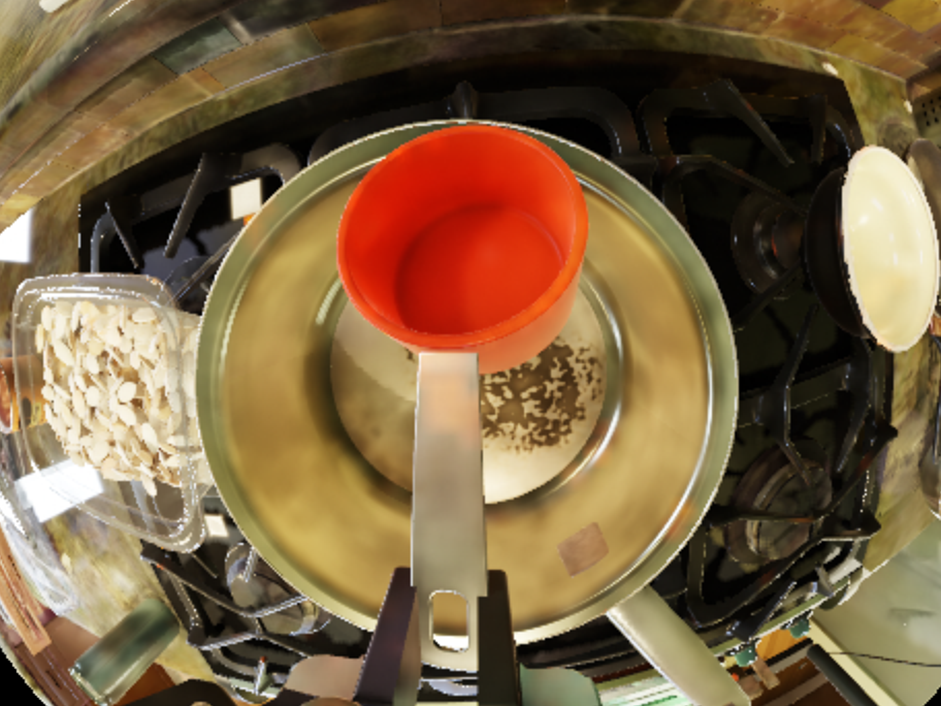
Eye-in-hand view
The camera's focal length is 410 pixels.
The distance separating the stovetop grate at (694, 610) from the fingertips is 0.281 m.
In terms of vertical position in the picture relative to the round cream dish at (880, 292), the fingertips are further down.
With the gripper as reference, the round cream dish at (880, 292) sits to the right.
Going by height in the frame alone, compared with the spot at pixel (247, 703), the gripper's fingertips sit higher.
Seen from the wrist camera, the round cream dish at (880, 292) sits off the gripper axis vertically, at 0.073 m up.
